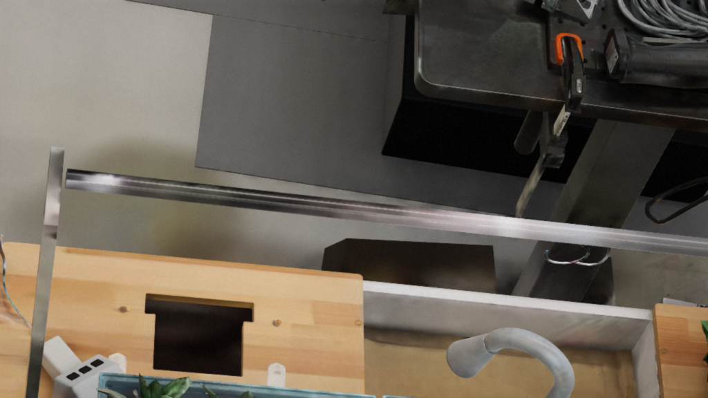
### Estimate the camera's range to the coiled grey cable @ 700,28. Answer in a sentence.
The distance between the lens and the coiled grey cable @ 700,28 is 2.24 metres.

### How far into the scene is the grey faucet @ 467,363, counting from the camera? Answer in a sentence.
The grey faucet @ 467,363 is at a depth of 1.97 metres.

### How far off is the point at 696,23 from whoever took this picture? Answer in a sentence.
In camera coordinates, the point at 696,23 has a depth of 2.24 metres.

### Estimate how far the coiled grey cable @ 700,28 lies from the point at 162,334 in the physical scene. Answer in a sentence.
The segment joining the point at 162,334 and the coiled grey cable @ 700,28 has a length of 0.69 metres.

